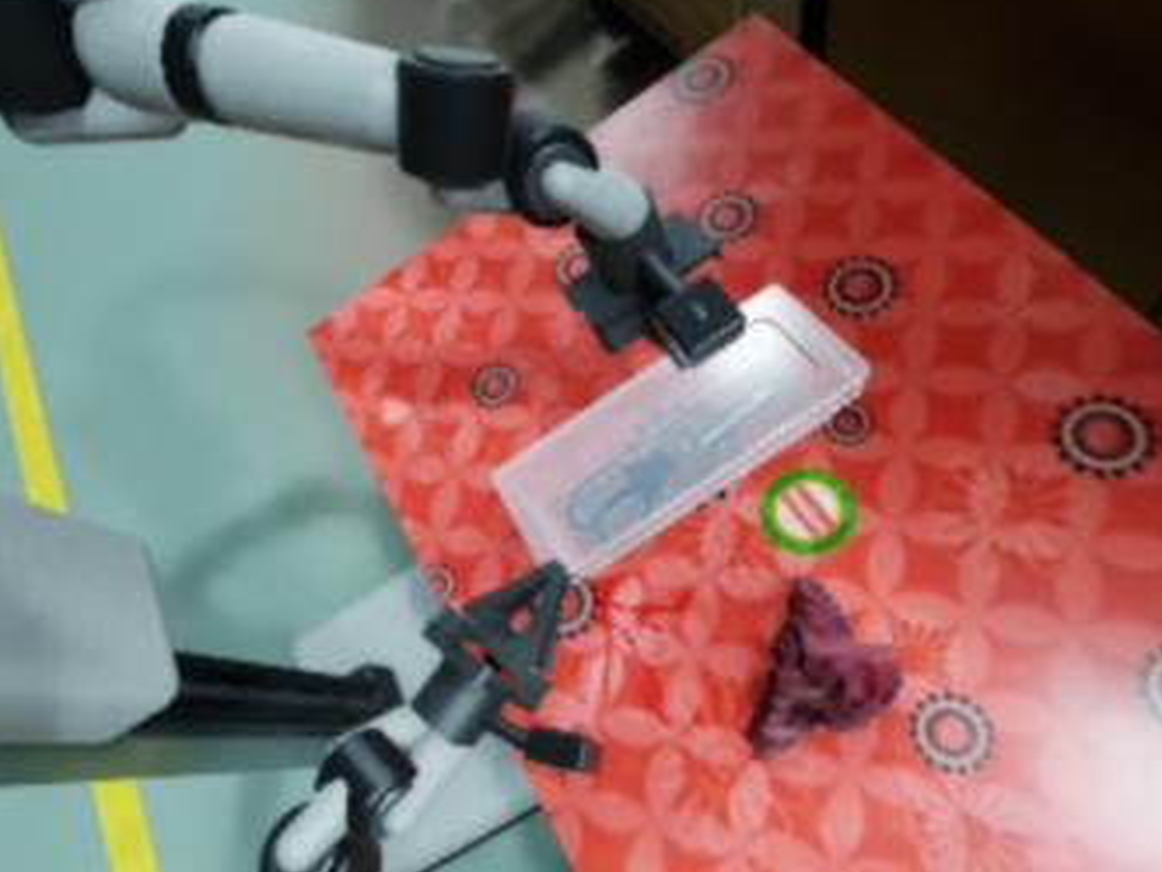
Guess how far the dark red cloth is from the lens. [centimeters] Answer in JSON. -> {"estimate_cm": 50}
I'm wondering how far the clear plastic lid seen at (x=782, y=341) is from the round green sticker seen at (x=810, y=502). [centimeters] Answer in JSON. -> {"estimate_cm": 14}
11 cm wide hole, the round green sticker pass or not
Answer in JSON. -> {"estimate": true}
